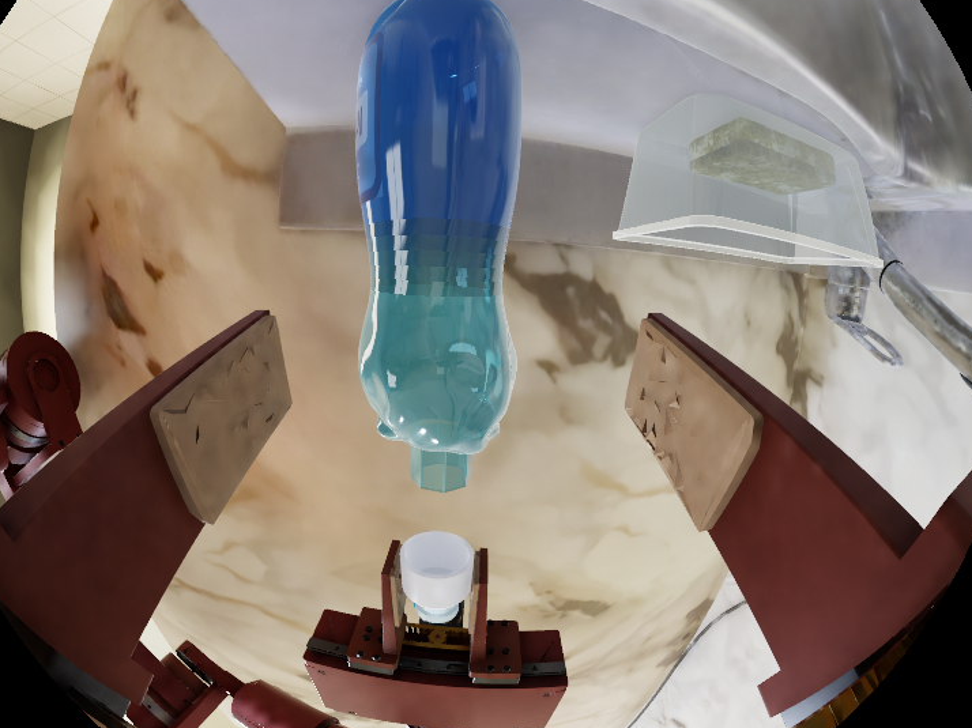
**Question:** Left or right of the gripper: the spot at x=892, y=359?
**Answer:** Right.

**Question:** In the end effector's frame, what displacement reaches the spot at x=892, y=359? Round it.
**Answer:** 31 cm right, 4 cm down, 6 cm forward.

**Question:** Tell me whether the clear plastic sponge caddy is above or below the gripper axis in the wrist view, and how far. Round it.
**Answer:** 5 cm up.

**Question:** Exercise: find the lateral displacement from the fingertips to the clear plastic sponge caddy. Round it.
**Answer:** 16 cm right.

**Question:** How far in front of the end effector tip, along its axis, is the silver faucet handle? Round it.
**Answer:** Approx. 12 cm.

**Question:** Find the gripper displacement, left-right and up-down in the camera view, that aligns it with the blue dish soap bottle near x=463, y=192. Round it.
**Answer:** 0 cm right, 3 cm up.

